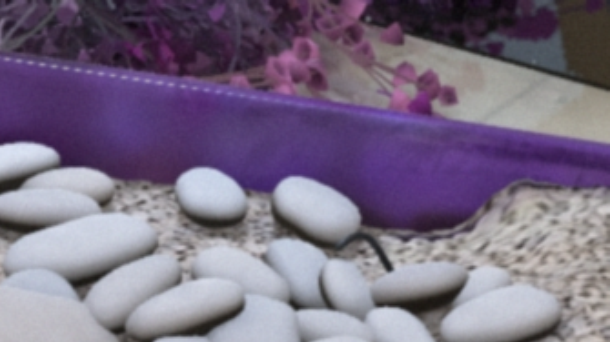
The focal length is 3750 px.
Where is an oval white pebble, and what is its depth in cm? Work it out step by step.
Location: (518, 321)
Opposite edges: (442, 340), (556, 302)
Apparent span = sqrt((556 - 442)^2 + (340 - 302)^2) = 120 px
Real span: about 3.2 cm
Distance from the camera = focal length * real span / apparent span = 3750 * 3.2 / 120 = 100.0 cm
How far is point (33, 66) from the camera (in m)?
1.08
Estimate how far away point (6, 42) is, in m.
1.13
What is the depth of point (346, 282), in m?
1.00
